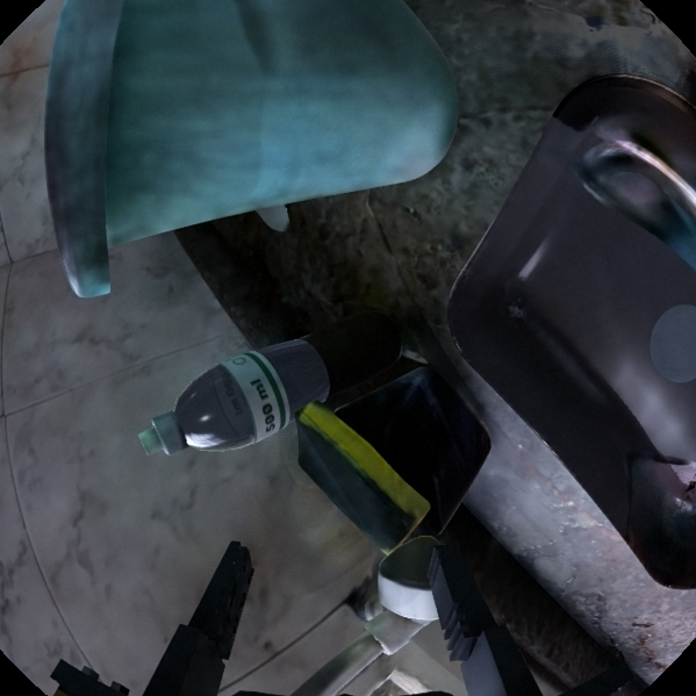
Between the spot at (536, 550) and the teal plastic container at (325, 80), the distance is 0.416 meters.
The estimated depth of the clear bottle at (282, 372) from the camera is 0.217 meters.
The estimated depth of the spot at (339, 450) from the camera is 0.195 meters.
The distance between the camera and the spot at (600, 526) comes out to 0.195 meters.
The distance from the clear bottle at (282, 372) to the spot at (339, 450) is 0.067 meters.
